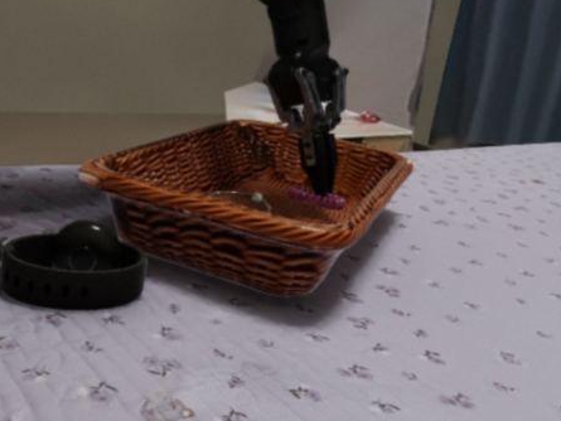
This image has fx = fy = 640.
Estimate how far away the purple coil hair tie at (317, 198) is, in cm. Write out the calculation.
Actual size ≈ 5.1 cm
Edge pixels: (287, 192), (345, 204)
Size in pixels = sqrt((345 - 287)^2 + (204 - 192)^2) = 59 px
Distance from the camera = focal length * actual size / size in pixels = 640 * 5.1 / 59 = 55.3 cm
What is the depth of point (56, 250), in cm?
39.5
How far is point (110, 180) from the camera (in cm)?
41.7
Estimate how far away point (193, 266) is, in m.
0.435
